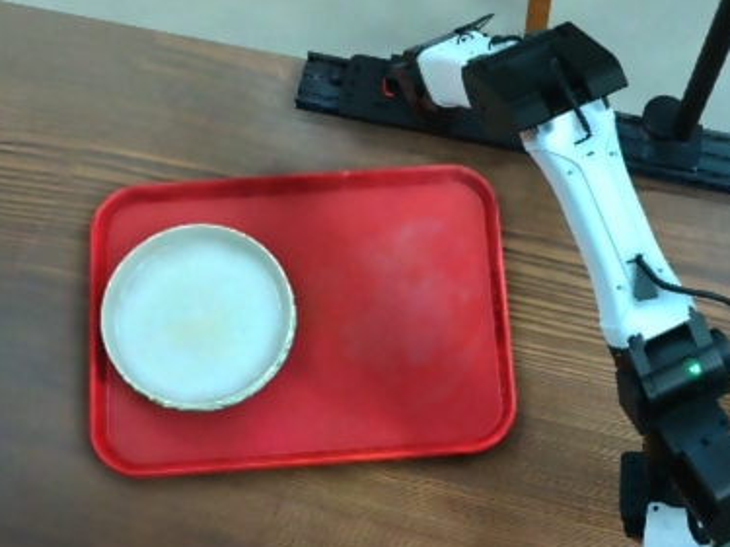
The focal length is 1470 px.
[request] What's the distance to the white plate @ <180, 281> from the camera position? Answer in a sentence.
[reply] The white plate @ <180, 281> has a depth from the camera of 1.46m.
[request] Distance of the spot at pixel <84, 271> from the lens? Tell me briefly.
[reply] The spot at pixel <84, 271> sits 1.49m from the camera.
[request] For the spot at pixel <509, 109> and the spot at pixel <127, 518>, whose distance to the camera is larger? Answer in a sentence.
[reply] From the camera's viewpoint, the farther of the spot at pixel <509, 109> and the spot at pixel <127, 518> is the spot at pixel <127, 518>.
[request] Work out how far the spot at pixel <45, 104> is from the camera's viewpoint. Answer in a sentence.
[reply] Seen from the camera, the spot at pixel <45, 104> lies at a depth of 1.56m.
